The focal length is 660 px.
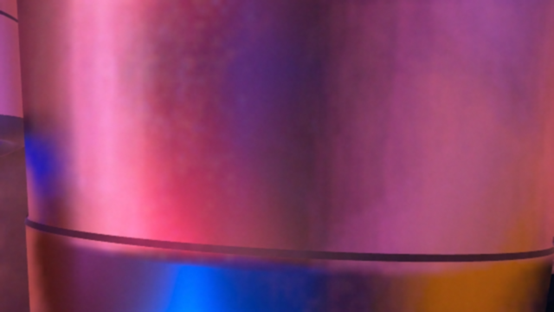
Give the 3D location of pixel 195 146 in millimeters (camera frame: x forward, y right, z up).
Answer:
(52, -6, 1)

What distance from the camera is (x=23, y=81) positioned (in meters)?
0.07

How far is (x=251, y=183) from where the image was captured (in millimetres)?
52

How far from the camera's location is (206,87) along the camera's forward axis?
2.04 inches

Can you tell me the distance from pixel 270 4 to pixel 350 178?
0.01m

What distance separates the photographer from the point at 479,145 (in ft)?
0.18

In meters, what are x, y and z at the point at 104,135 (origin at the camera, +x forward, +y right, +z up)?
(0.056, -0.015, 0.002)

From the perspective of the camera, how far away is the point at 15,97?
0.280 ft

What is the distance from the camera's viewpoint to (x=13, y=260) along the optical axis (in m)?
0.12

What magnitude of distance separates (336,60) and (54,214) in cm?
3.0

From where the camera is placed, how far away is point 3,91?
0.08 metres

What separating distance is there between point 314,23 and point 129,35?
0.01 meters

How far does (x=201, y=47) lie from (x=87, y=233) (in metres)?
0.02

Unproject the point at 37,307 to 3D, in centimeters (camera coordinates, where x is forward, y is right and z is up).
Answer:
(6.5, -2.4, -1.5)

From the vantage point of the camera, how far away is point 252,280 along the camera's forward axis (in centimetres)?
5.2

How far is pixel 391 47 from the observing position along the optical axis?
0.05 meters
